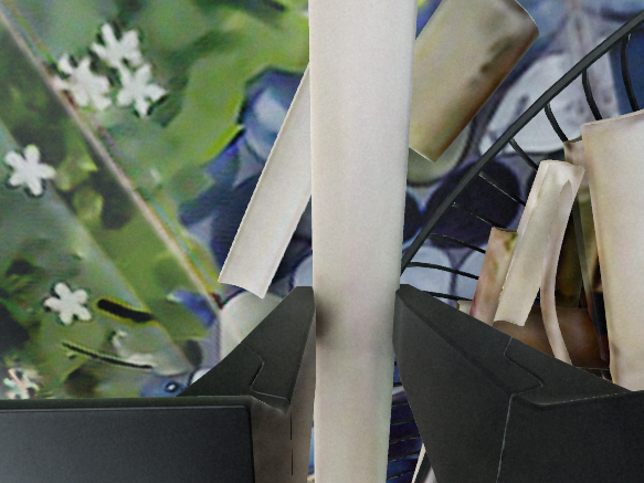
Who's closer to the camera, the wide bamboo stub at 462,81 or the large pale bamboo slat at 636,161? Use a full sentence.
Out of the wide bamboo stub at 462,81 and the large pale bamboo slat at 636,161, closest to the camera is the large pale bamboo slat.
So how far is the point at 495,237 from the wide bamboo stub at 462,81? Use a full sentence.
A straight line from the point at 495,237 to the wide bamboo stub at 462,81 would be 6.0 cm long.
Please tell me whether the long pale bamboo strip at 362,139 or the point at 495,237 is farther from the camera. Use a full sentence.
Between the long pale bamboo strip at 362,139 and the point at 495,237, the one lying at greater depth is the point at 495,237.
Distance between the long pale bamboo strip at 362,139 and the point at 289,232 please
Use a full sentence.
A straight line from the long pale bamboo strip at 362,139 to the point at 289,232 would be 12.0 cm long.
4.8 cm: is the point at 423,318 farther than that from the camera?
Yes
From this vantage point, how far off is the point at 359,209? Use a full sentence.
The range from the camera to the point at 359,209 is 9.4 cm.
Is the point at 495,284 or is the point at 366,51 the farther one from the camera? Use a full sentence.
Comparing the point at 495,284 with the point at 366,51, the object at greater depth is the point at 495,284.
